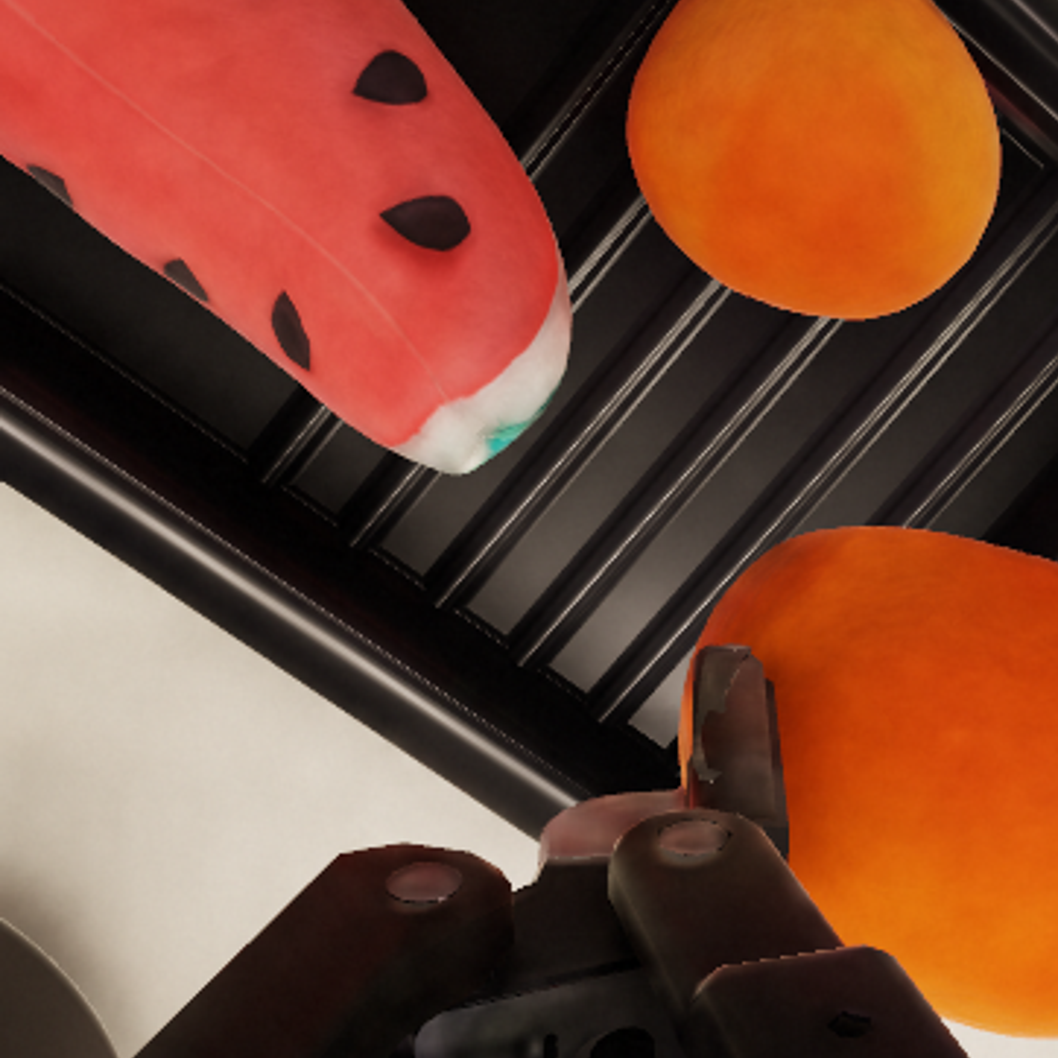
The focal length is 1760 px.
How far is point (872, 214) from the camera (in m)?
0.24
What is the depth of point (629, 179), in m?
0.28
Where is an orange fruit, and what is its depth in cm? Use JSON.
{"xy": [849, 217], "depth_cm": 23.8}
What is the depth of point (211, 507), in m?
0.27
